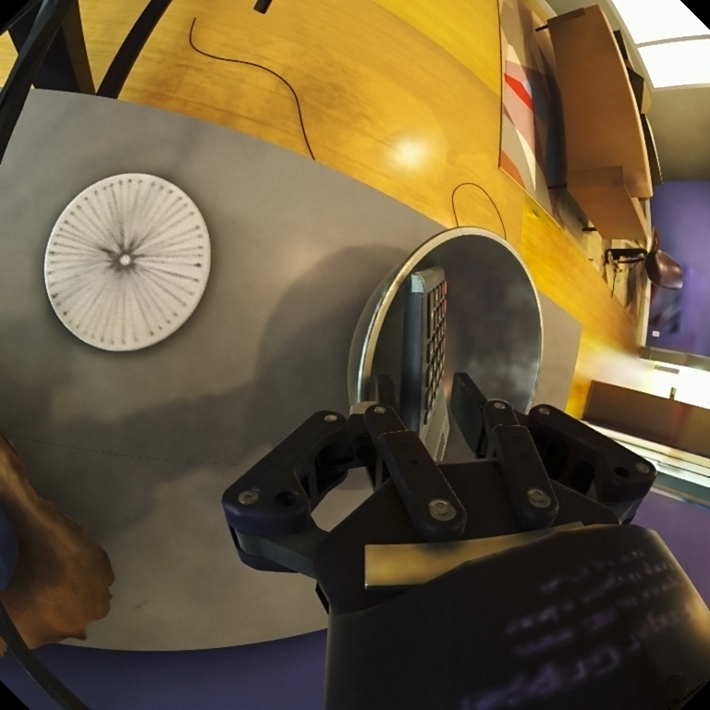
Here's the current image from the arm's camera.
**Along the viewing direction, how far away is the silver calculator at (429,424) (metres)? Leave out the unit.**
0.208

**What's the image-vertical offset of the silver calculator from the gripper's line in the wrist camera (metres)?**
down 0.038

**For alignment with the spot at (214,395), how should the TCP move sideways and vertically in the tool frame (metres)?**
left 0.124, down 0.017

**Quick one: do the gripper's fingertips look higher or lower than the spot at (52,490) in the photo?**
higher

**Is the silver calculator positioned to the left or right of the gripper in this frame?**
right

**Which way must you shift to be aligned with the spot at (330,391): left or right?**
left

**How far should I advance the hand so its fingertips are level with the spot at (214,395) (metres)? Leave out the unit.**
0.023

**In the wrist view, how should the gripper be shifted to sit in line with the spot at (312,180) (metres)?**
left 0.065, up 0.119

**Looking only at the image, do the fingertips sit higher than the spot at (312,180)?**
no

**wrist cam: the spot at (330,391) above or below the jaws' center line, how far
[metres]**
down 0.033

